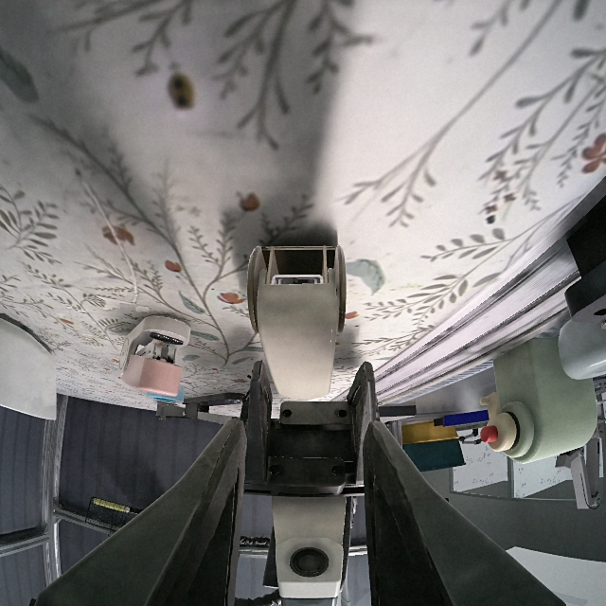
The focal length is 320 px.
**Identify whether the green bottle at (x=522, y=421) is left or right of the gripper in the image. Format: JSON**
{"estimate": "right"}

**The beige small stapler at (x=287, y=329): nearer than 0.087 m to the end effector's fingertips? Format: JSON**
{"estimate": true}

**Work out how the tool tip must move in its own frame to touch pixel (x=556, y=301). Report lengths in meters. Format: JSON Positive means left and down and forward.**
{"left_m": -0.135, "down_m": -0.018, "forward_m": 0.057}

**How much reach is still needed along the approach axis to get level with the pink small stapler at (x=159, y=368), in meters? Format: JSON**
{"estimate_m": 0.043}

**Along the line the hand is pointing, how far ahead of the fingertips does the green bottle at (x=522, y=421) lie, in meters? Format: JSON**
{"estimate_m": 0.048}

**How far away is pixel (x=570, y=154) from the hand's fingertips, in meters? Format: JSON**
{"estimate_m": 0.113}

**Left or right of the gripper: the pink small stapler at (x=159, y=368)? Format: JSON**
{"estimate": "left"}

